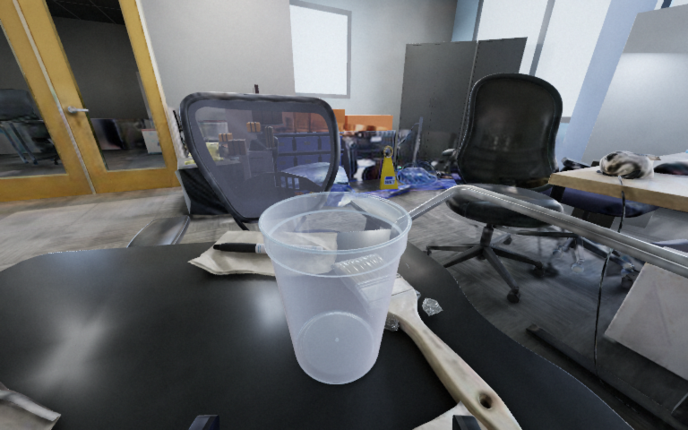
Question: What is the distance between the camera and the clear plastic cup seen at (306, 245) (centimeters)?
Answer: 19.5 cm

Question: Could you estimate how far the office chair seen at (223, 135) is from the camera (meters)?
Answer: 0.813 m

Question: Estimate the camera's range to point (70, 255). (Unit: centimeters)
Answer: 31.0 cm

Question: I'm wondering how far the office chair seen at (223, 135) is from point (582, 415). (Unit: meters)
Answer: 0.950 m

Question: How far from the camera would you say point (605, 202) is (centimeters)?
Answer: 128.6 cm

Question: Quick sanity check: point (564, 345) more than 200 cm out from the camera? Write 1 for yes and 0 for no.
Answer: 0

